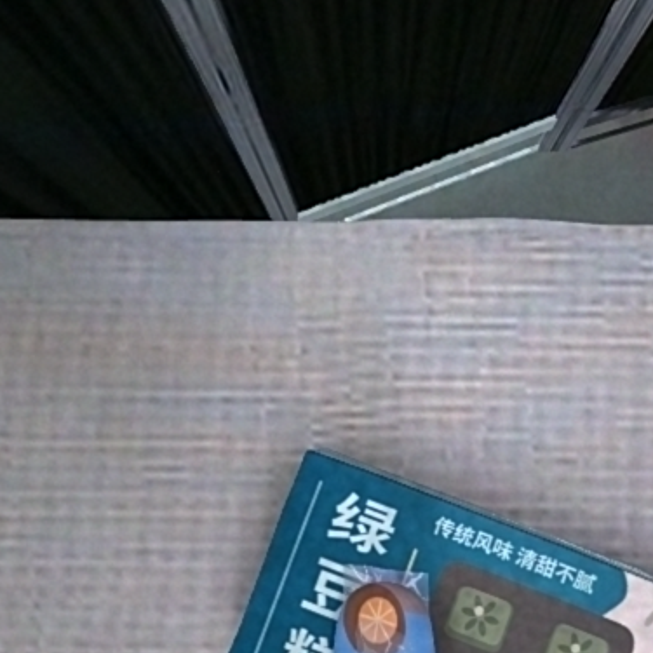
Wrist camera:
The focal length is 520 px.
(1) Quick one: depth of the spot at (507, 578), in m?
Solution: 0.170 m
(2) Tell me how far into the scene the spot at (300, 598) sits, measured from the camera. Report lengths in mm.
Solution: 177 mm
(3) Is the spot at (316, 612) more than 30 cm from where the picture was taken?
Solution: no
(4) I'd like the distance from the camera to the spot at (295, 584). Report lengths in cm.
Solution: 17.9 cm
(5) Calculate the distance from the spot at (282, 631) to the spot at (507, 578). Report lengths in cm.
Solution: 8.5 cm
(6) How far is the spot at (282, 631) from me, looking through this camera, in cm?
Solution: 17.5 cm
